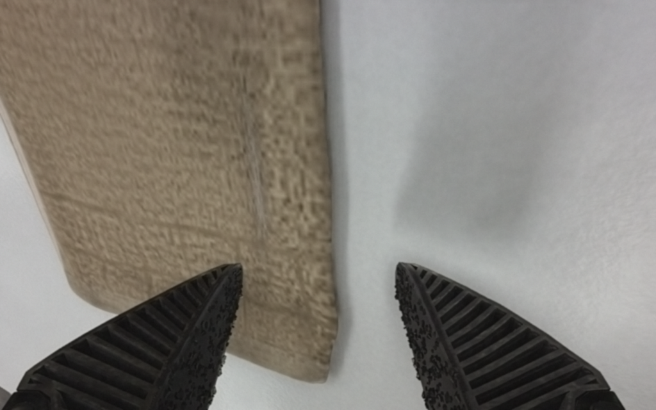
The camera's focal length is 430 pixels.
Which is the far one, the point at (209,256) or the point at (450,0)?
(A) the point at (450,0)
(B) the point at (209,256)
B
distance from the point at (414,119) to the point at (114,332)?
(A) 9 cm
(B) 15 cm
(C) 5 cm
A
please estimate depth for the point at (352,89)
(A) 20 cm
(B) 4 cm
(C) 12 cm
(D) 7 cm
C
